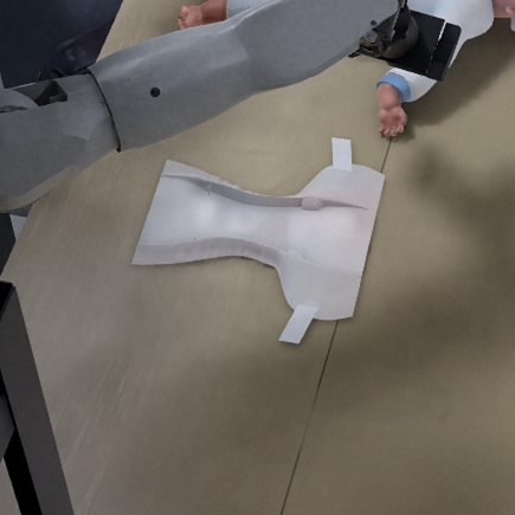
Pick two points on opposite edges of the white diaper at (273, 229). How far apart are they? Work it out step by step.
Physical size: about 27.4 cm
Edge pixels: (152, 201), (366, 252)
Size in the image = sqrt((366 - 152)^2 + (252 - 201)^2) = 220 px
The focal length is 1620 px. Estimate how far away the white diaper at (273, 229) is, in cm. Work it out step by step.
Depth = focal length * physical size / size in the image = 1620 * 27.4 / 220 = 201.8 cm
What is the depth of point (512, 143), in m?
2.037
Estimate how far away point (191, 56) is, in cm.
167.5
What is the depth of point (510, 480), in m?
1.746
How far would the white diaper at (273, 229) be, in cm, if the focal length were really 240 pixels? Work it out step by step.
Depth = focal length * physical size / size in the image = 240 * 27.4 / 220 = 29.9 cm
